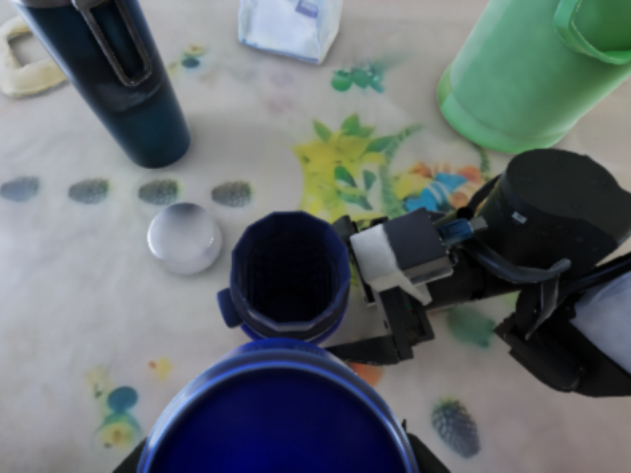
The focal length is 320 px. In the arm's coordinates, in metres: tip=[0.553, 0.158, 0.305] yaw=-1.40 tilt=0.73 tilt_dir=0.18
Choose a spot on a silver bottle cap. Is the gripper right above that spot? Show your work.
Silver bottle cap: pixel (189, 235)
Spot straight below the gripper: (282, 390)
Error right in the picture ≈ -0.094 m
Error up in the picture ≈ 0.139 m
Picture right, in the arm's axes = (cos(yaw), sin(yaw)) = (cos(-1.40), sin(-1.40)) = (0.170, -0.985)
Picture up, in the arm's axes = (-sin(yaw), cos(yaw)) = (0.985, 0.170)
Move = error right * picture right + error up * picture up = -0.094 * (0.170, -0.985) + 0.139 * (0.985, 0.170) = (0.121, 0.116) m
Target = tip + move = (0.553, 0.158) + (0.121, 0.116) = (0.674, 0.274) m
Distance to move = sqrt(0.121^2 + 0.116^2) = 0.168 m
Lined up (within 0.02 m)? 0.168 >= 0.02, so no
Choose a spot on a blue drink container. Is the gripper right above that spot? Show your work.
Blue drink container: pixel (303, 267)
Spot straight below the gripper: (282, 390)
Error right in the picture ≈ 0.015 m
Error up in the picture ≈ 0.088 m
Picture right, in the arm's axes = (cos(yaw), sin(yaw)) = (cos(-1.40), sin(-1.40)) = (0.170, -0.985)
Picture up, in the arm's axes = (-sin(yaw), cos(yaw)) = (0.985, 0.170)
Move = error right * picture right + error up * picture up = 0.015 * (0.170, -0.985) + 0.088 * (0.985, 0.170) = (0.089, 0.000) m
Target = tip + move = (0.553, 0.158) + (0.089, 0.000) = (0.642, 0.158) m
Distance to move = sqrt(0.089^2 + 0.000^2) = 0.089 m
Lined up (within 0.02 m)? 0.089 >= 0.02, so no
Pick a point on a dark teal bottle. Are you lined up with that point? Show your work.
Dark teal bottle: pixel (142, 111)
Spot straight below the gripper: (282, 390)
Error right in the picture ≈ -0.138 m
Error up in the picture ≈ 0.245 m
Picture right, in the arm's axes = (cos(yaw), sin(yaw)) = (cos(-1.40), sin(-1.40)) = (0.170, -0.985)
Picture up, in the arm's axes = (-sin(yaw), cos(yaw)) = (0.985, 0.170)
Move = error right * picture right + error up * picture up = -0.138 * (0.170, -0.985) + 0.245 * (0.985, 0.170) = (0.218, 0.178) m
Target = tip + move = (0.553, 0.158) + (0.218, 0.178) = (0.771, 0.336) m
Distance to move = sqrt(0.218^2 + 0.178^2) = 0.281 m
Lined up (within 0.02 m)? 0.281 >= 0.02, so no
